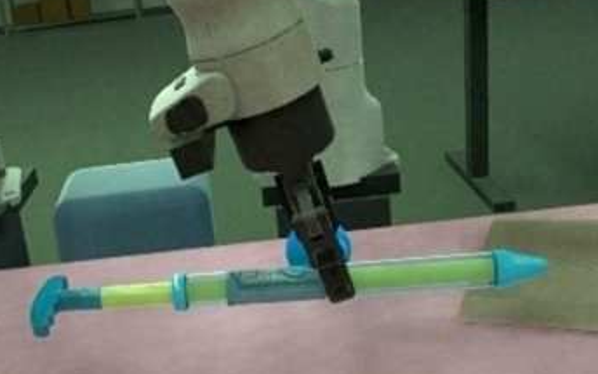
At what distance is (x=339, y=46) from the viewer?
1.069m

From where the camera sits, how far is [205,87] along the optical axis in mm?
627

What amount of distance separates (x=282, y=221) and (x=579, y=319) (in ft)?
1.411

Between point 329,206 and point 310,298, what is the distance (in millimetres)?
86

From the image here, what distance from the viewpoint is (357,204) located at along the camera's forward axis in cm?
111.2

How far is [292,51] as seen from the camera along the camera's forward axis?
62.4cm

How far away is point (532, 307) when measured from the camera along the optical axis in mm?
802

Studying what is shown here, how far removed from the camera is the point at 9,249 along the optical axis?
3.824 feet

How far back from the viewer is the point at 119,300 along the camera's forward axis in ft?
2.337

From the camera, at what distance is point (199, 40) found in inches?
24.50

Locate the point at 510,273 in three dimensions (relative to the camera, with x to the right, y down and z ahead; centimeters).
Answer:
(16.6, 6.9, 72.3)

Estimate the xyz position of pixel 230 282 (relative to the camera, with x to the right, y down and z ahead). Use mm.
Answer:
(-55, 77, 713)

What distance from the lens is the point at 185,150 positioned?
63.2cm

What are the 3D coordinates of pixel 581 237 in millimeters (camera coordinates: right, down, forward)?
(275, 50, 906)

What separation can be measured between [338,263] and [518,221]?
1.043 ft

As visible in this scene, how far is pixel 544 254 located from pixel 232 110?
407 mm
